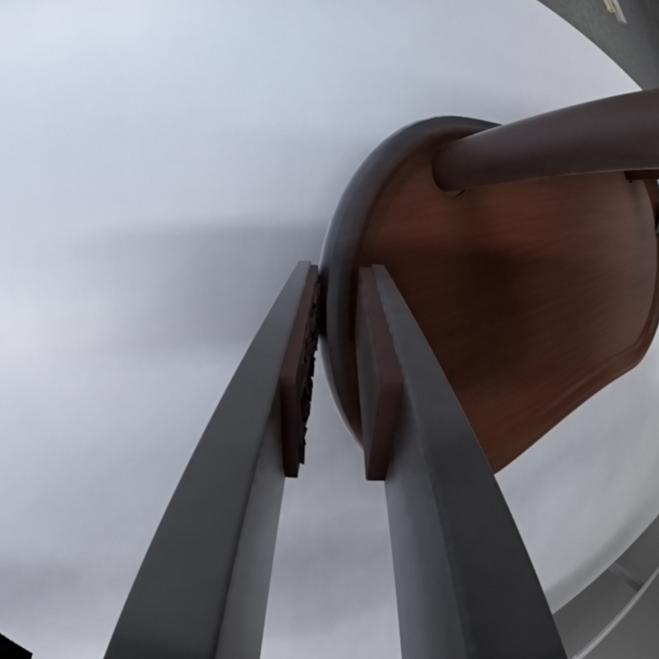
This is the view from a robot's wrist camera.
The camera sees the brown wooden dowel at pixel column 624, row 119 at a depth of 3.9 cm.
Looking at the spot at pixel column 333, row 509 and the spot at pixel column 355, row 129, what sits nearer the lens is the spot at pixel column 355, row 129.
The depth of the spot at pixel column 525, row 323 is 12.3 cm.
